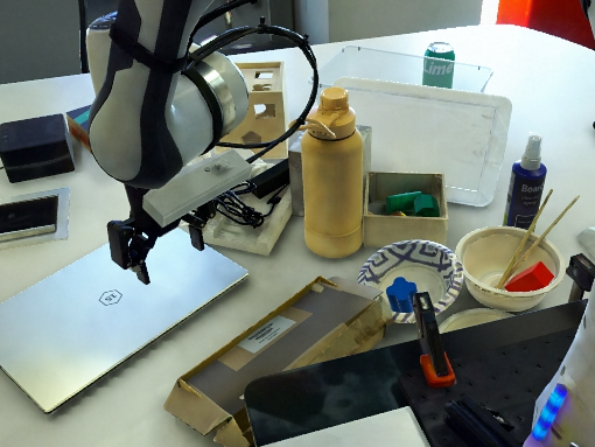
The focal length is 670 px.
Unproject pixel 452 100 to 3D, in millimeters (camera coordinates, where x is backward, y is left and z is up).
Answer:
(-1200, -277, 219)

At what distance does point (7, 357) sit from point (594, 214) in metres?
0.93

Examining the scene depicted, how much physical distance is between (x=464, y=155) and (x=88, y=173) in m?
0.70

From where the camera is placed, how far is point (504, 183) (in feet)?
3.95

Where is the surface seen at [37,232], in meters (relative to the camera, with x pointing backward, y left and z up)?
(-1.147, 0.435, -0.016)

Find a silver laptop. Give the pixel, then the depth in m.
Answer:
(34,336), 0.934 m

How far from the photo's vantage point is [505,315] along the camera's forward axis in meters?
0.92

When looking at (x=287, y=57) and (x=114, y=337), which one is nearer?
(x=114, y=337)

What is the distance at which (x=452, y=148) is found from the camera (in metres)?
1.18

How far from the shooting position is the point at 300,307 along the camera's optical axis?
929 mm

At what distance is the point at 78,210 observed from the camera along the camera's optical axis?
3.941 feet

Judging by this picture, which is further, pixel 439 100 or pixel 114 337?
pixel 439 100

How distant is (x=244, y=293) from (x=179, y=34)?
52.0 centimetres

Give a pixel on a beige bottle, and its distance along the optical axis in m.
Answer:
[335,175], 0.964 m

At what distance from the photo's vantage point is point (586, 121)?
136.6cm

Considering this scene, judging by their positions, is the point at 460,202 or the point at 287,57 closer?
the point at 460,202

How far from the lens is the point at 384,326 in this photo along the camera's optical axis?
885mm

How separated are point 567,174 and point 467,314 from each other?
0.45m

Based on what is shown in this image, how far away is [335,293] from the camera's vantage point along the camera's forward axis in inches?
36.71
